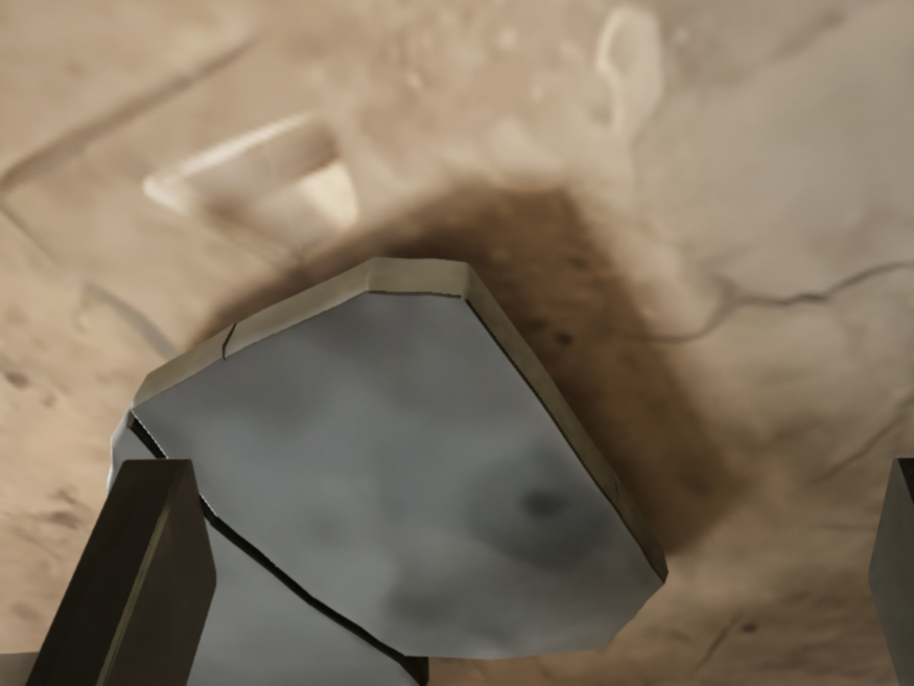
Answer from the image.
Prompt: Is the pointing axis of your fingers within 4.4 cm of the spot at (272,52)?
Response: nope

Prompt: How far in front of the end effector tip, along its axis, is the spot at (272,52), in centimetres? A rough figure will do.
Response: ~21 cm

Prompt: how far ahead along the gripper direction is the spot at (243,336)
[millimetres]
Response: ~186 mm

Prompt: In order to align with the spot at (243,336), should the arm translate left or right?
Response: left

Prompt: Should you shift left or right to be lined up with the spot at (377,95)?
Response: left

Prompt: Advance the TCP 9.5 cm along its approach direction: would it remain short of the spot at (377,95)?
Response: yep

